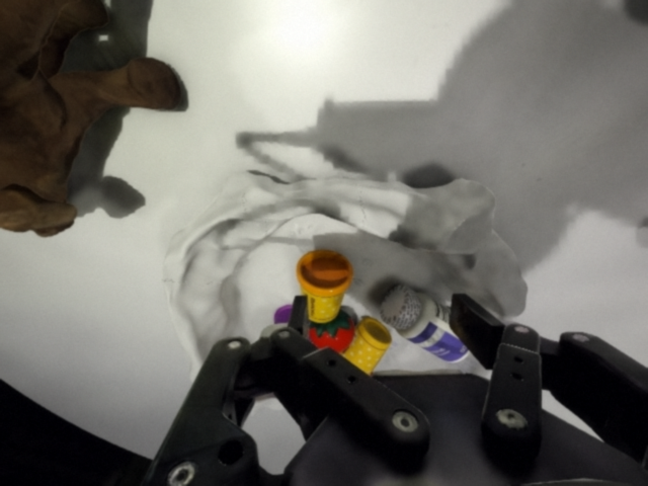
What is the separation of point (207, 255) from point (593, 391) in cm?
24.0

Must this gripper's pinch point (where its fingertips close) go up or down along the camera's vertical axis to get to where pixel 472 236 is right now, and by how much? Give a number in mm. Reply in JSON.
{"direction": "up", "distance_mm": 40}

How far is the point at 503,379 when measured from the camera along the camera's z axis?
0.08m

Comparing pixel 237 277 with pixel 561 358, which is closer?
pixel 561 358

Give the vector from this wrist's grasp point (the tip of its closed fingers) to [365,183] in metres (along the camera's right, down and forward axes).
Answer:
(0.001, -0.081, 0.046)

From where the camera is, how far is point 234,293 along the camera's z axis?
286 mm

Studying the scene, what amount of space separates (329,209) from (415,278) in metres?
0.13

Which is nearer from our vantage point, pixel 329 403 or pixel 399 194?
pixel 329 403

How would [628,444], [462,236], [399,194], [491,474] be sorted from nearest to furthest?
1. [491,474]
2. [628,444]
3. [462,236]
4. [399,194]

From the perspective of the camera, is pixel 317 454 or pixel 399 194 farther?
pixel 399 194

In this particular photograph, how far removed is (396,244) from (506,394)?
18.7 centimetres

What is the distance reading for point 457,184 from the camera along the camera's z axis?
20.5cm

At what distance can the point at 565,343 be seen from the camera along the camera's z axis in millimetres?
106

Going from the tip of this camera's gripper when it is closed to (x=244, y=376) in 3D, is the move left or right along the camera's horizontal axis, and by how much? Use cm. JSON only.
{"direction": "left", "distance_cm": 6.1}

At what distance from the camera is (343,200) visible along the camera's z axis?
191 mm

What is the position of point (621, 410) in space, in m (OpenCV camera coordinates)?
(0.093, 0.052, 0.087)

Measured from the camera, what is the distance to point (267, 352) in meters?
0.11

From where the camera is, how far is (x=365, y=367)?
28.4 centimetres

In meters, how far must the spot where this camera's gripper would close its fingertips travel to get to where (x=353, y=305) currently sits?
0.13

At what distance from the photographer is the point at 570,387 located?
105 millimetres

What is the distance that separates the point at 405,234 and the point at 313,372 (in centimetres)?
12.6

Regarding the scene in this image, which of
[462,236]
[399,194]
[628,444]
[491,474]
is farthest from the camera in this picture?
[399,194]

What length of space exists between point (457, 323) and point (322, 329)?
143 millimetres

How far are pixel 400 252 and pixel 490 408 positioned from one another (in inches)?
7.71

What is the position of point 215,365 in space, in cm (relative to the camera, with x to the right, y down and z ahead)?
(-3.6, 4.1, 9.3)

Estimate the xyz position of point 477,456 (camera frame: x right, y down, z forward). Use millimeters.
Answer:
(35, 49, 64)

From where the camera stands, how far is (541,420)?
0.07m
